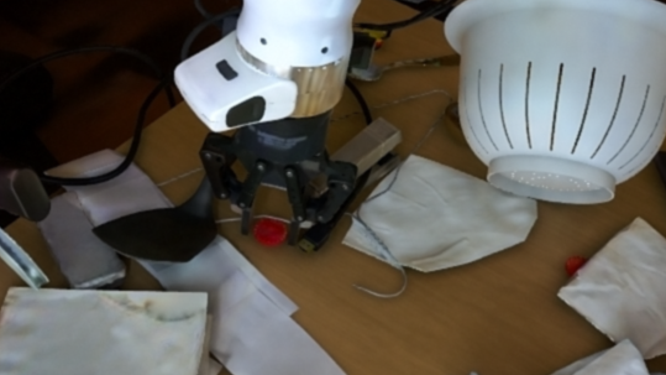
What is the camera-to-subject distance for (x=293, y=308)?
2.259 feet

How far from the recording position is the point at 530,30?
70.8cm

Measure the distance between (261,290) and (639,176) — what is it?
0.471 metres

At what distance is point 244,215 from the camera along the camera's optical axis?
28.11 inches

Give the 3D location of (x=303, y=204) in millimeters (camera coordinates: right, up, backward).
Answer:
(-26, -15, -687)

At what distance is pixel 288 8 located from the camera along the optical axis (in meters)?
0.516

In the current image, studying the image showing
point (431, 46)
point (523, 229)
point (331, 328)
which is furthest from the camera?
point (431, 46)

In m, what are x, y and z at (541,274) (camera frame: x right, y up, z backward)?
(0.206, -0.085, -0.760)

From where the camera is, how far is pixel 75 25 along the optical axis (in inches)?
86.45

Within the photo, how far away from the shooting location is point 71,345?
609 millimetres

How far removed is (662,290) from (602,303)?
3.14 inches

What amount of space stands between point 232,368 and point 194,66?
0.246m

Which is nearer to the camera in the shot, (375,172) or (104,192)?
(104,192)

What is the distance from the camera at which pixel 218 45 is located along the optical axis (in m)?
0.583

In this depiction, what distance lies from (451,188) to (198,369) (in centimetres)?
34.7

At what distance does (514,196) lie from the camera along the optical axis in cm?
83.1

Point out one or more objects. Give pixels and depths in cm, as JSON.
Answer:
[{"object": "white bowl", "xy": [630, 42], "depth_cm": 69.1}, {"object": "white tissue", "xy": [639, 291], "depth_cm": 74.7}]

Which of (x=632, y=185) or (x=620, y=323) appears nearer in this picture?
(x=620, y=323)
